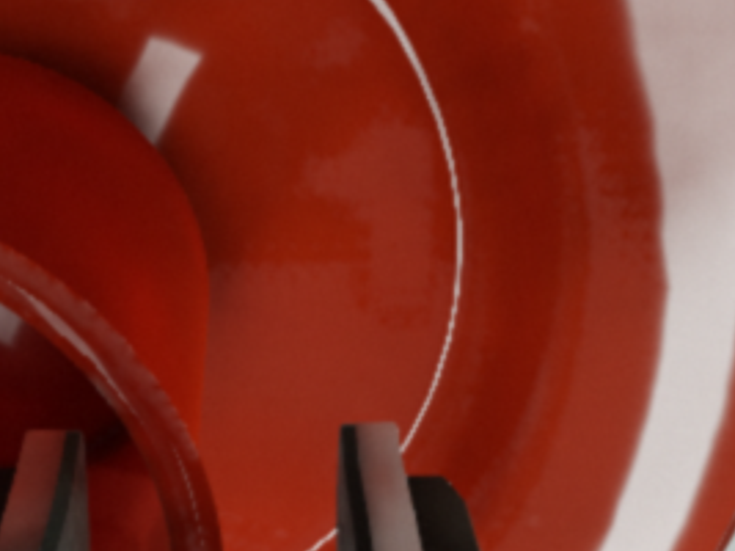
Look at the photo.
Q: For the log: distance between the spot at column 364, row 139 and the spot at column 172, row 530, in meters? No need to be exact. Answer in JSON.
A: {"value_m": 0.09}
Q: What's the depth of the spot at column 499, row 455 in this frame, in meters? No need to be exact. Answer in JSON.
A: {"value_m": 0.23}
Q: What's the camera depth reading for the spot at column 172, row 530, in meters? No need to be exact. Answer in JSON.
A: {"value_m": 0.14}
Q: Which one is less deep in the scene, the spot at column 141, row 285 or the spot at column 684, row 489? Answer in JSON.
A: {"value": "spot at column 141, row 285"}
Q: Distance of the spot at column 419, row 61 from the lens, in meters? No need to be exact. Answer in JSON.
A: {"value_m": 0.21}
